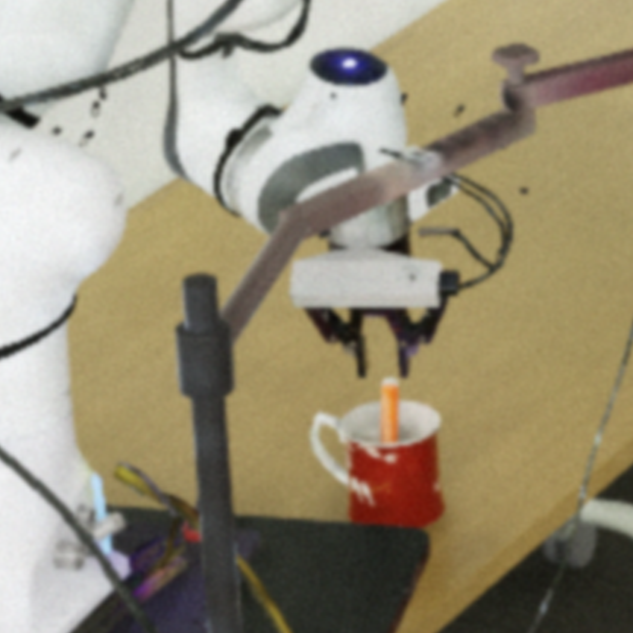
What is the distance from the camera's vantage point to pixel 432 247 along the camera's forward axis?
4.702m

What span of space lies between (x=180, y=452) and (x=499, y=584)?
1.340m

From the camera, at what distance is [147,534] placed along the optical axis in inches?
147.59

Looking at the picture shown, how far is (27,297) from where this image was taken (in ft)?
11.348

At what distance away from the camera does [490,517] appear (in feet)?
13.604

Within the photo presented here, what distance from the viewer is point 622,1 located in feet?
17.395

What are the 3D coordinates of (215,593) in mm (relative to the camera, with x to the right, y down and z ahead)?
(-72, 199, 3199)

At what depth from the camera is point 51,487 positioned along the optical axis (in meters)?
3.546

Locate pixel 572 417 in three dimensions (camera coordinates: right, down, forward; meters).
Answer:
(0.248, 0.098, 4.320)

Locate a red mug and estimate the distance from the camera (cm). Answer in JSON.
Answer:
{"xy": [391, 493], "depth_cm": 411.3}

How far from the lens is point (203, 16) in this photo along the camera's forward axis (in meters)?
3.773

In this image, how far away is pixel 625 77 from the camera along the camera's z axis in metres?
3.539
